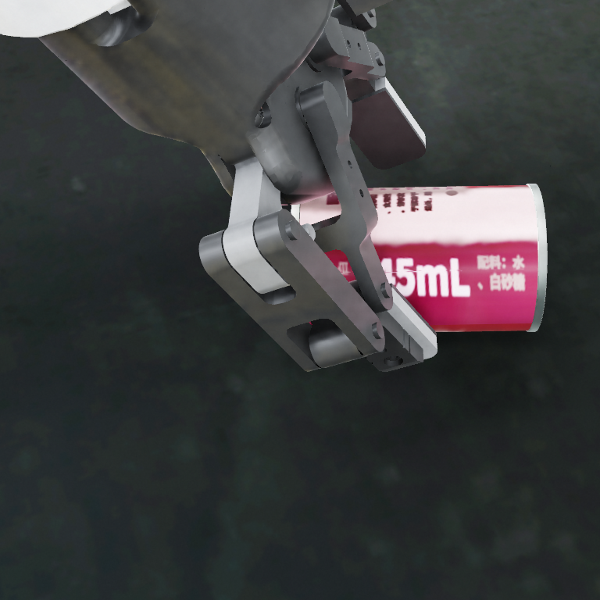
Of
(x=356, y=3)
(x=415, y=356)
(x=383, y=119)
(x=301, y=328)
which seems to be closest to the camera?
(x=356, y=3)

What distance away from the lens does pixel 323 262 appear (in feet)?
0.908

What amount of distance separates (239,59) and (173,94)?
1.9 centimetres

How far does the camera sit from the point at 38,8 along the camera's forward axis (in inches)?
9.12

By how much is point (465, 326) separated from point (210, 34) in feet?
0.520

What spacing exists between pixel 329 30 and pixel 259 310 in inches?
3.45

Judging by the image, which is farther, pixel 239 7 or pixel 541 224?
pixel 541 224

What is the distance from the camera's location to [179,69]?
0.830ft

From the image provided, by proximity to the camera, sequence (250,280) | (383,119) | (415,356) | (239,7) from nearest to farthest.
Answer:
1. (239,7)
2. (250,280)
3. (415,356)
4. (383,119)

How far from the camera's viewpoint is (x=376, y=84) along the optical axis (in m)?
0.369

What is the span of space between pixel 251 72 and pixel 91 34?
0.128ft

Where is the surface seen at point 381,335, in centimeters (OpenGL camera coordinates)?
(2.3, -1.0, -29.5)

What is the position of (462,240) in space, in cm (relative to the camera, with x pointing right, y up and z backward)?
(5.5, 2.0, -34.9)

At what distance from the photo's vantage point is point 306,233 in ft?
0.894

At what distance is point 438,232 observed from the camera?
1.149 feet

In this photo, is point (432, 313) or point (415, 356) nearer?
point (415, 356)

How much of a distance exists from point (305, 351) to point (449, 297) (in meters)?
0.076

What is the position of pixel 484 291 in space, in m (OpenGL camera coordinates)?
(0.063, 0.003, -0.351)

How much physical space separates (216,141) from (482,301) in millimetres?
123

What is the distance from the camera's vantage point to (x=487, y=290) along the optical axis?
0.350 m

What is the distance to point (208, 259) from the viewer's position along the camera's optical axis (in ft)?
0.880

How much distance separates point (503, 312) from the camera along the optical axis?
0.356 meters

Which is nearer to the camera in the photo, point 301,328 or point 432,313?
point 301,328
